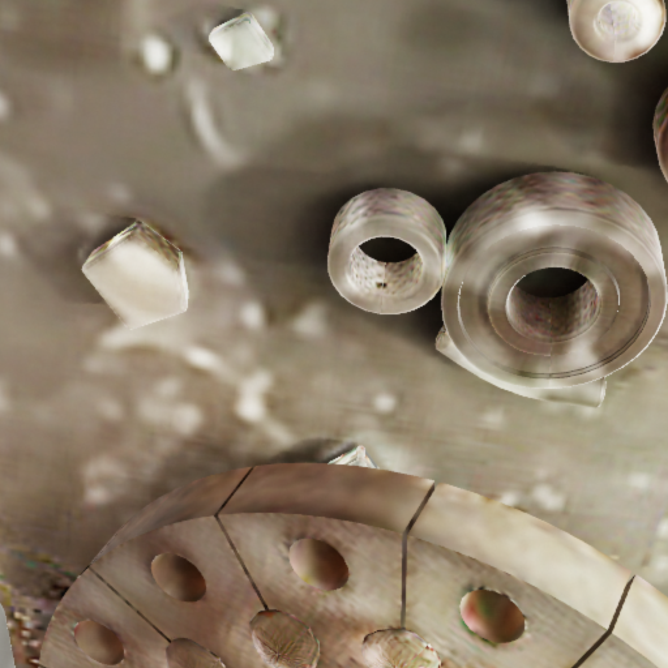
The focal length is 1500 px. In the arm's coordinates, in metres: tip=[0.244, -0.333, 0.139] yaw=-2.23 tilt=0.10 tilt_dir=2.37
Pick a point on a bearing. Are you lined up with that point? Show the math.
Bearing: pixel (551, 345)
Going straight down, the gripper lands at: (466, 68)
Error right in the image ≈ 0.012 m
Error up in the image ≈ -0.037 m
Image right, in the arm's axes = (cos(yaw), sin(yaw)) = (cos(-2.23), sin(-2.23)) = (-0.612, -0.790)
Image up, in the arm's axes = (-sin(yaw), cos(yaw)) = (0.790, -0.612)
Move = error right × image right + error up × image up = 0.012 × (-0.612, -0.790) + (-0.037) × (0.790, -0.612) = (-0.037, 0.013) m
Goal = tip + move = (0.244, -0.333) + (-0.037, 0.013) = (0.207, -0.320) m
Length of the move = √((-0.037)² + 0.013²) = 0.039 m
Lined up (within 0.02 m)? 0.039 ≥ 0.02, so no
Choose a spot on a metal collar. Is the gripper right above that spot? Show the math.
Metal collar: pixel (422, 234)
Going straight down, the gripper lands at: (466, 68)
Error right in the image ≈ -0.005 m
Error up in the image ≈ -0.019 m
Image right, in the arm's axes = (cos(yaw), sin(yaw)) = (cos(-2.23), sin(-2.23)) = (-0.612, -0.790)
Image up, in the arm's axes = (-sin(yaw), cos(yaw)) = (0.790, -0.612)
Move = error right × image right + error up × image up = -0.005 × (-0.612, -0.790) + (-0.019) × (0.790, -0.612) = (-0.012, 0.016) m
Goal = tip + move = (0.244, -0.333) + (-0.012, 0.016) = (0.232, -0.317) m
Length of the move = √((-0.012)² + 0.016²) = 0.02000 m
Lined up (within 0.02 m)? 0.02000 ≥ 0.02, so no
